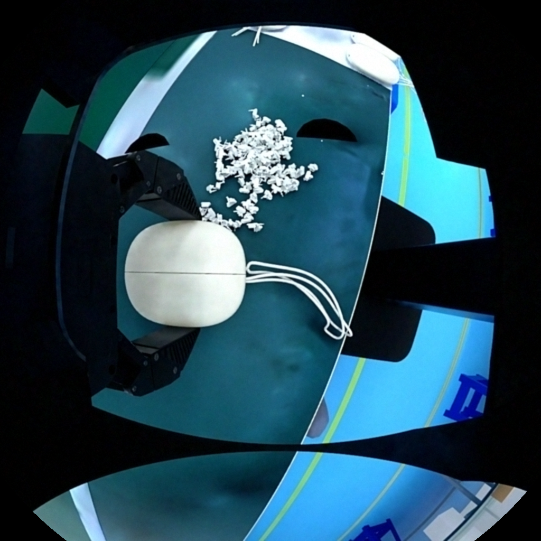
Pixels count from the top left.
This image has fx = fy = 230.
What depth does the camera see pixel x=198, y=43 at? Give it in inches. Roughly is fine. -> 9 inches
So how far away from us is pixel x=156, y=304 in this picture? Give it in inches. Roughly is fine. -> 7 inches
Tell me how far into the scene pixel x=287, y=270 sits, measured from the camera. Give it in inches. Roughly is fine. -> 10 inches
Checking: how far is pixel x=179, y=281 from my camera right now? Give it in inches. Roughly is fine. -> 7 inches
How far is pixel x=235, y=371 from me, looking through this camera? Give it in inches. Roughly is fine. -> 10 inches
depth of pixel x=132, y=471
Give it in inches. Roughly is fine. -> 9 inches
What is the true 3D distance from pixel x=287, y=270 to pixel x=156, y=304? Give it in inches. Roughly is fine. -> 6 inches
